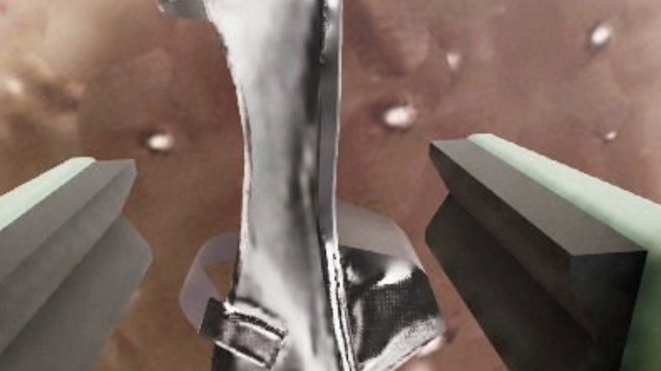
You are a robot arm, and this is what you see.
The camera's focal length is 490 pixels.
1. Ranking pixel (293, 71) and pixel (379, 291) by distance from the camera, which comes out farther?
pixel (379, 291)
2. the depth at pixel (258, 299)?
~13.6 cm
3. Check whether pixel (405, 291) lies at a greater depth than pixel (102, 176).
yes
